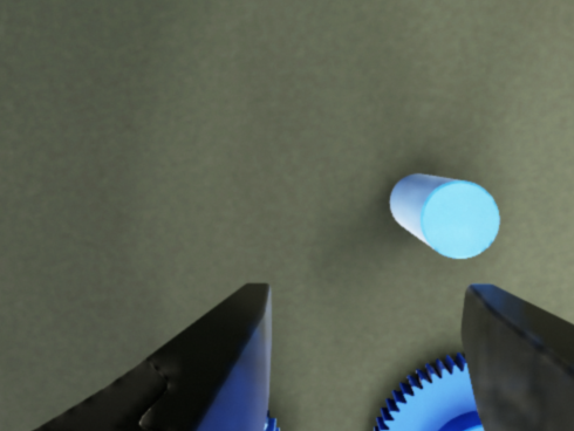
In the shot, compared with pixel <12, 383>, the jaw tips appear higher.
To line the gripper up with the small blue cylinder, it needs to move 0.9 inches to the right.
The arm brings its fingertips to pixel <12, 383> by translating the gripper 3.9 inches to the left, 2.4 inches down and 2.4 inches forward.
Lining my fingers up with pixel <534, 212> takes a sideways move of 2.2 inches to the right.
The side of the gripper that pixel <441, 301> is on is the right.
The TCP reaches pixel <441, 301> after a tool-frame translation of 1.2 inches to the right, 1.4 inches down and 2.7 inches forward.
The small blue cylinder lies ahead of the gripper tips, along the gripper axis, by 1.1 inches.
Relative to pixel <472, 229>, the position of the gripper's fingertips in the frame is lower.
